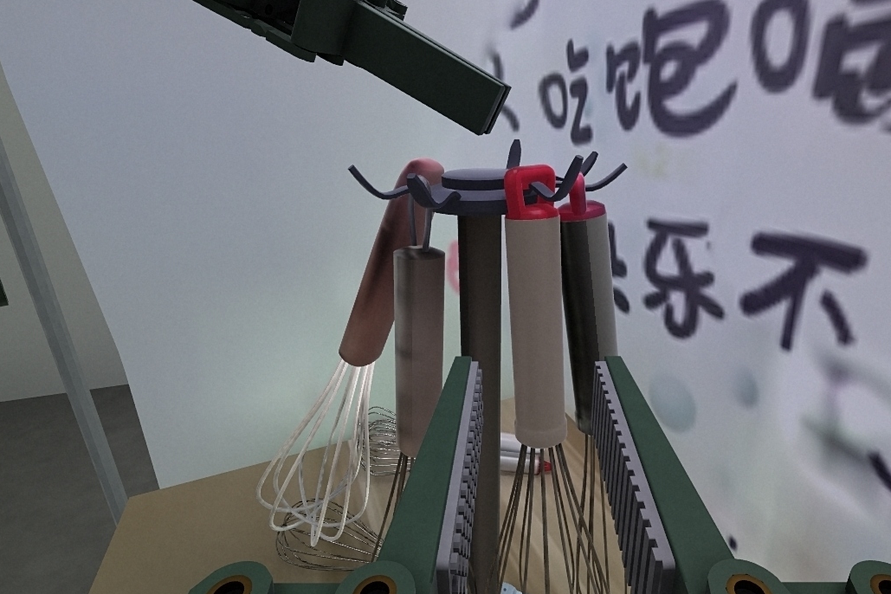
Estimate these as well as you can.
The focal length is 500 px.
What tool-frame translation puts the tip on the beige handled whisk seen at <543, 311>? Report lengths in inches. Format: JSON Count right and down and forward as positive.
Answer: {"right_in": 0.2, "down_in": -0.2, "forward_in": 2.0}
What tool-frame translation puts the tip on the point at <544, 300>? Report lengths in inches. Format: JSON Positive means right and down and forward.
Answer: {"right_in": 0.2, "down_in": -0.4, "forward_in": 2.0}
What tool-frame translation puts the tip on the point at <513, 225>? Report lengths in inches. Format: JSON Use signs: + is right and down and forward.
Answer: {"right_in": -0.3, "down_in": -1.5, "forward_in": 2.2}
